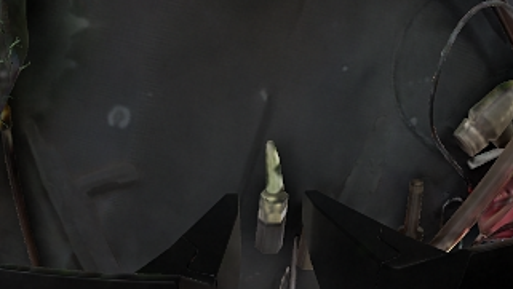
Please say if the thin reddish-brown rod seen at (35,262) is on the left or right of the tool.
Options: left | right
Answer: left
Should the hand be moved left or right to match up with the spot at (360,181)?
Options: left | right
Answer: right
